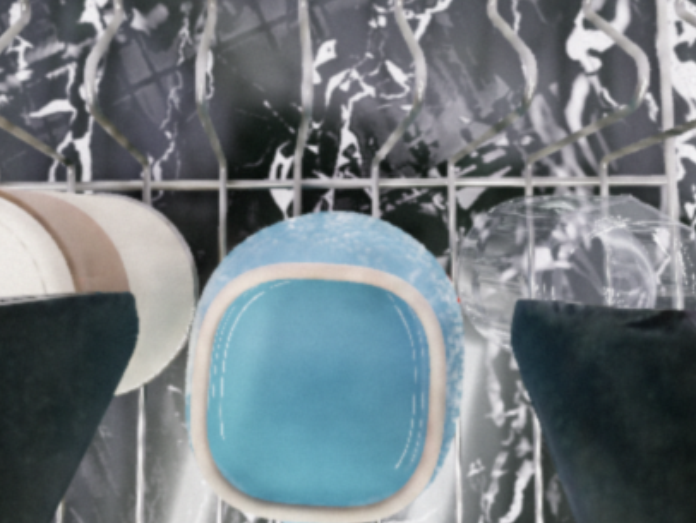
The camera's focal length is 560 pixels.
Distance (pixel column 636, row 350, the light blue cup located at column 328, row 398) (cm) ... 6.1
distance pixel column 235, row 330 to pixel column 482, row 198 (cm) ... 16.1
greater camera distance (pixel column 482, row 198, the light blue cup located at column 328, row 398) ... pixel column 482, row 198
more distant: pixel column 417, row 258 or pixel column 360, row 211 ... pixel column 360, row 211
